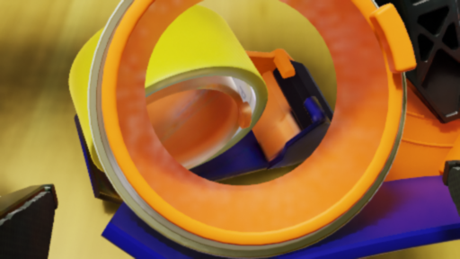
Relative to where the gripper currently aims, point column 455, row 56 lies 7.0 cm to the right and 0.7 cm up.
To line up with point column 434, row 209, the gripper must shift right.
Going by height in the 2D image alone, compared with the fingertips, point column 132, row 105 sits higher.
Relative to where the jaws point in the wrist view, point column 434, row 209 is 2.3 cm down.
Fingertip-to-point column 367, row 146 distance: 3.9 cm.
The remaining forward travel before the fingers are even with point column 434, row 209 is 2.0 cm.
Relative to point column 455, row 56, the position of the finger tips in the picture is lower.
